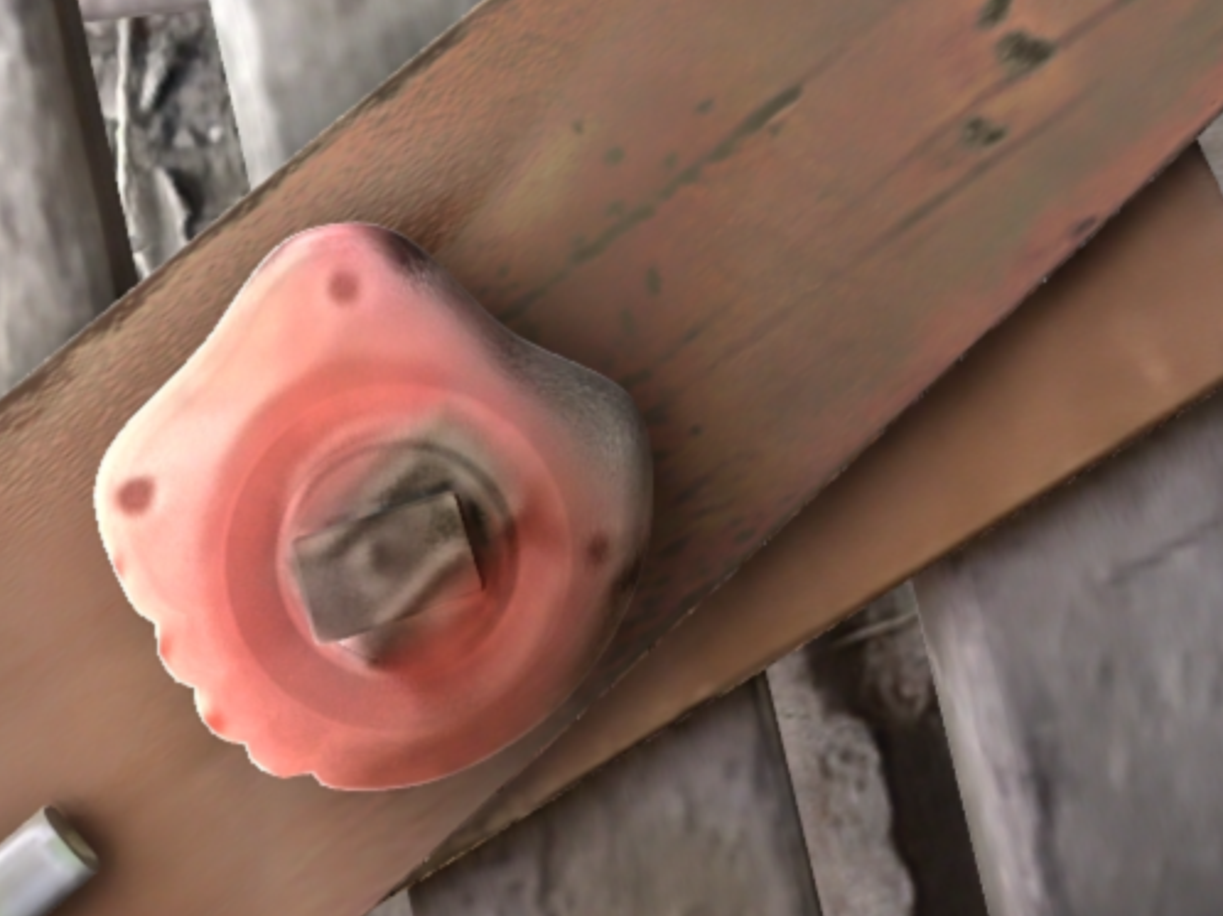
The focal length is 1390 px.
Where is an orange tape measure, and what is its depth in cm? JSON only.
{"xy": [320, 475], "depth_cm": 19.3}
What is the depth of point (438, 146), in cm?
22.6
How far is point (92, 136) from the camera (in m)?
0.24
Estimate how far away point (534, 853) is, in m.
0.24
